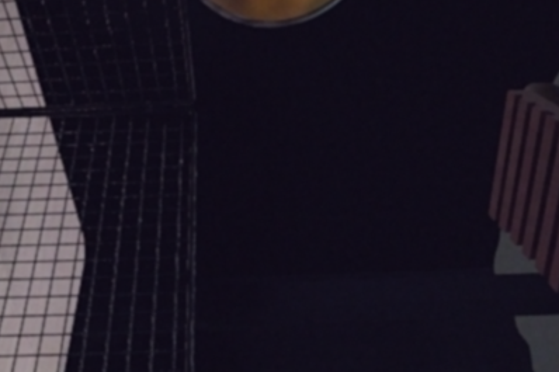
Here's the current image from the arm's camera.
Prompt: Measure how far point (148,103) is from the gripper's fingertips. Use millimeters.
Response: 375 mm.

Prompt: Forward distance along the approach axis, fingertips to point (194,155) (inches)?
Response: 12.5 in.

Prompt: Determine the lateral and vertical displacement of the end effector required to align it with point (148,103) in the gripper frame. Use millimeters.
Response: Left 57 mm, down 94 mm.

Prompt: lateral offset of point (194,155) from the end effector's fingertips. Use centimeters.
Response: Left 2.1 cm.

